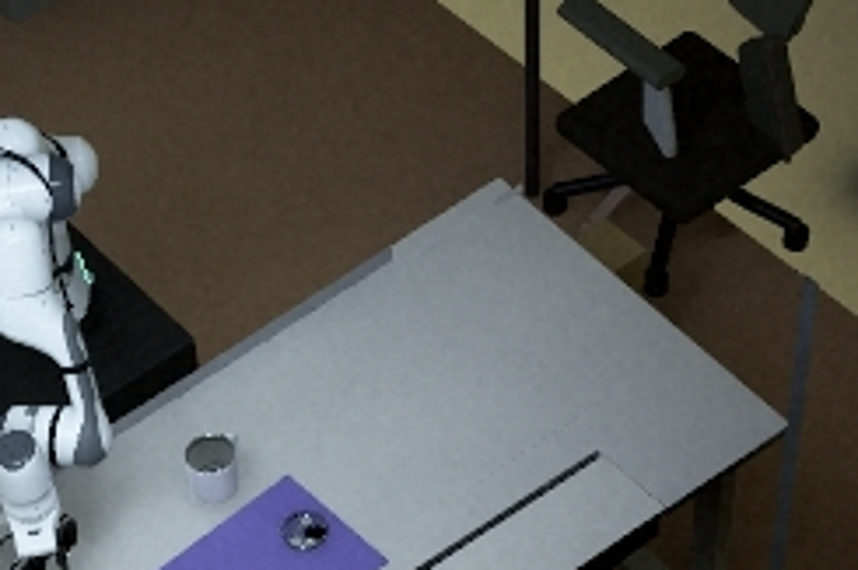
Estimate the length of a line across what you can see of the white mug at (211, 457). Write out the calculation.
True span ~ 12.0 cm
Endpoints: (211, 433), (211, 502)
Span in the image = 502 - 433 = 69 px
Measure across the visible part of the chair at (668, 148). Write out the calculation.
True span ~ 45.2 cm
Endpoints: (578, 148), (801, 148)
Span in the image = 801 - 578 = 223 px
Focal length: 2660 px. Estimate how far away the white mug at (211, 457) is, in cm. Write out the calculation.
Distance from the camera = focal length * true span / span in the image = 2660 * 12.0 / 69 = 462.6 cm
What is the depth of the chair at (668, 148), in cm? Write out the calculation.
Distance from the camera = focal length * true span / span in the image = 2660 * 45.2 / 223 = 539.2 cm
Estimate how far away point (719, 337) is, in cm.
553.3
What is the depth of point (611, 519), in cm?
446.4
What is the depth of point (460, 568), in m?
4.45
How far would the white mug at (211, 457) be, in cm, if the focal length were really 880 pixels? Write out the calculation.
Distance from the camera = focal length * true span / span in the image = 880 * 12.0 / 69 = 153.0 cm
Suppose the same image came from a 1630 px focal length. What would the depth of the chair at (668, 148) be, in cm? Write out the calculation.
Distance from the camera = focal length * true span / span in the image = 1630 * 45.2 / 223 = 330.4 cm
